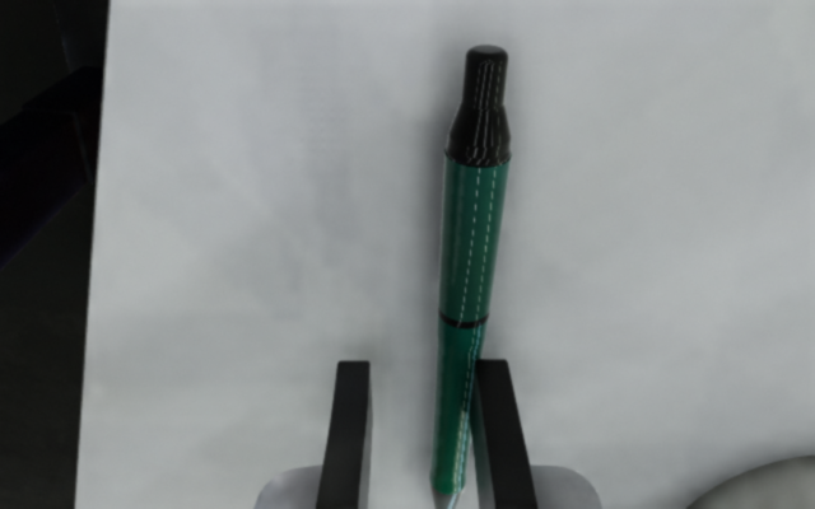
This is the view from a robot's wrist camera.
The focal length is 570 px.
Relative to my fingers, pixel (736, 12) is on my right.
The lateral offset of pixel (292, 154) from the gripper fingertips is 26 mm to the left.
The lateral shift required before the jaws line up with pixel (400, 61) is 5 mm to the left.
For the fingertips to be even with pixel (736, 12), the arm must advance 12 mm.
